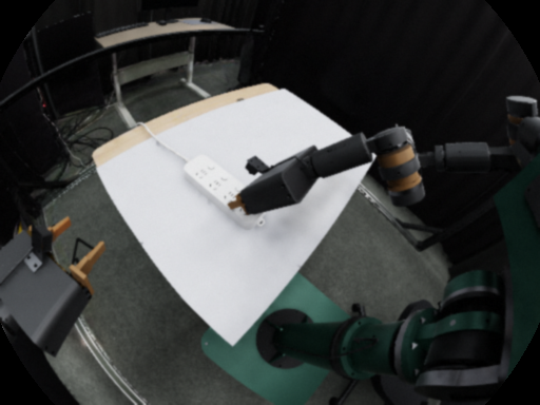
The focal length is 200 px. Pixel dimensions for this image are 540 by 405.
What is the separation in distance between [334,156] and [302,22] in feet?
5.752

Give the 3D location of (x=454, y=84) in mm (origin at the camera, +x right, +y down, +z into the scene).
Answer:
(1290, -824, 832)

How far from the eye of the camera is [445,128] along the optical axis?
3.448 feet

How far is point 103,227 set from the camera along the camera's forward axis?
877 mm

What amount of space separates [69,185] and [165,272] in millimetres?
1261

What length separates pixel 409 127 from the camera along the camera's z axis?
1.241 metres

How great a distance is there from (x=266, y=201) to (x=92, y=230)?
1160 millimetres

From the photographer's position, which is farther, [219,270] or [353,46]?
[353,46]

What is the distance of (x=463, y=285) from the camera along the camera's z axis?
161 mm

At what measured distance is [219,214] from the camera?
416mm

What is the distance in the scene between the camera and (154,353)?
653mm

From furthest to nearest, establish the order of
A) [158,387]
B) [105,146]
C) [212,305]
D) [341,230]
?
[341,230]
[158,387]
[105,146]
[212,305]

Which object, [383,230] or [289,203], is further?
[383,230]

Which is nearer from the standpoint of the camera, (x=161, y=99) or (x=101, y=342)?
(x=101, y=342)

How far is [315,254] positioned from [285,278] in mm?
856

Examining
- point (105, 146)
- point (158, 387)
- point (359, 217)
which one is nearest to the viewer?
point (105, 146)

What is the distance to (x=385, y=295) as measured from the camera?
1.150 m

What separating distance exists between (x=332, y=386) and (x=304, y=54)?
94.00 inches

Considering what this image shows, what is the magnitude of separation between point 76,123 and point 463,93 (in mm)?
3081

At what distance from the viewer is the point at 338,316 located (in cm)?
75.3

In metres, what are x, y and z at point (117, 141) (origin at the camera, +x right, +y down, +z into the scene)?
(-0.438, -0.174, 0.452)

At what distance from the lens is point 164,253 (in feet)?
1.106

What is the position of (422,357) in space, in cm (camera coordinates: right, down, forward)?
(20.9, 21.2, 16.5)
